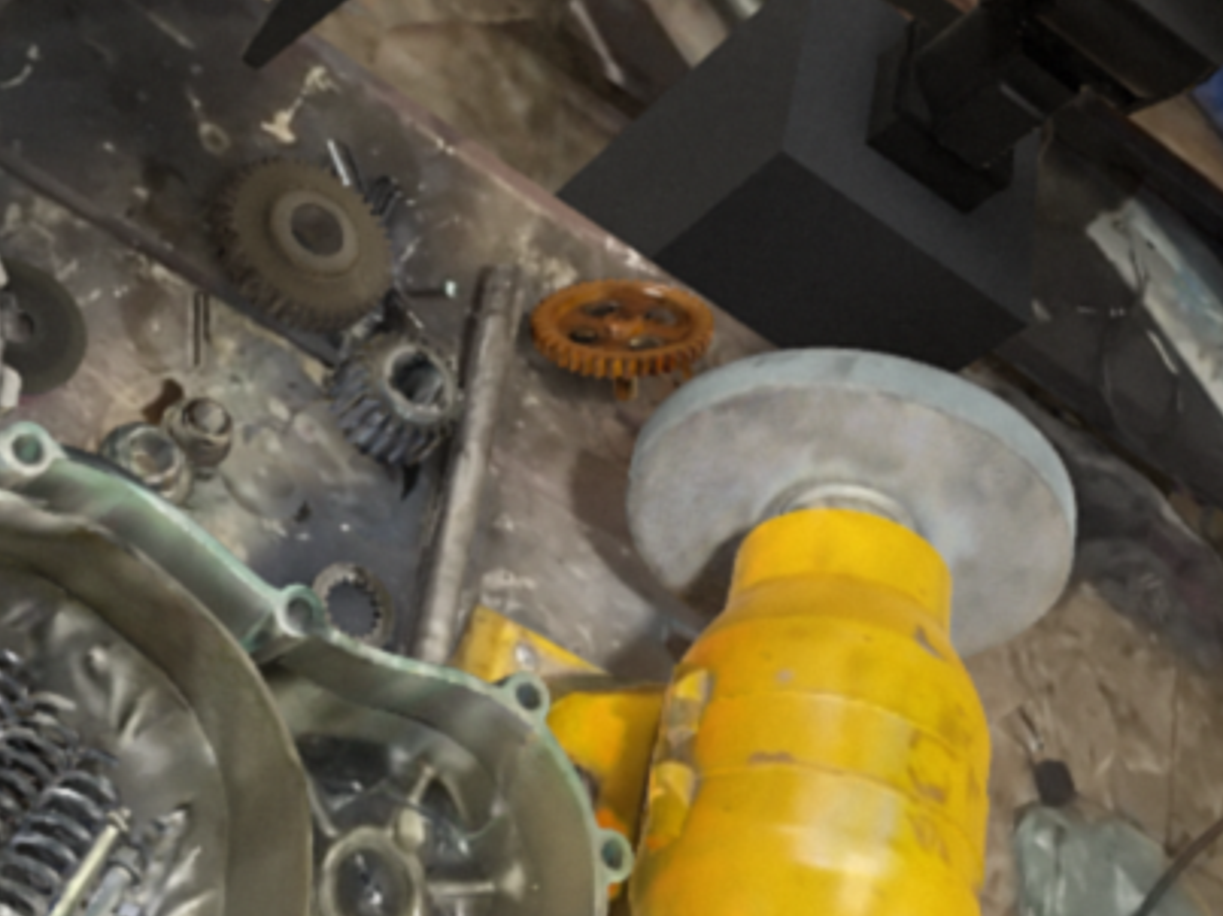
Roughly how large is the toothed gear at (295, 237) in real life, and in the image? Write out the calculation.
Actual size ≈ 6.0 cm
Opposite edges: (234, 176), (369, 312)
Size in the image = √((369 − 234)² + (312 − 176)²) = 192 px
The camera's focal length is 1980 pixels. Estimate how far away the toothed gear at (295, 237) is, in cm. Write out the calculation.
Distance from the camera = focal length × actual size / size in the image = 1980 × 6.0 / 192 = 61.9 cm
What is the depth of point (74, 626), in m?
0.427
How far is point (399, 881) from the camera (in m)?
0.442
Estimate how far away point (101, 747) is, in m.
0.439
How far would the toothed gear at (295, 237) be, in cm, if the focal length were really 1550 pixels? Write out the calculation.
Distance from the camera = focal length × actual size / size in the image = 1550 × 6.0 / 192 = 48.4 cm
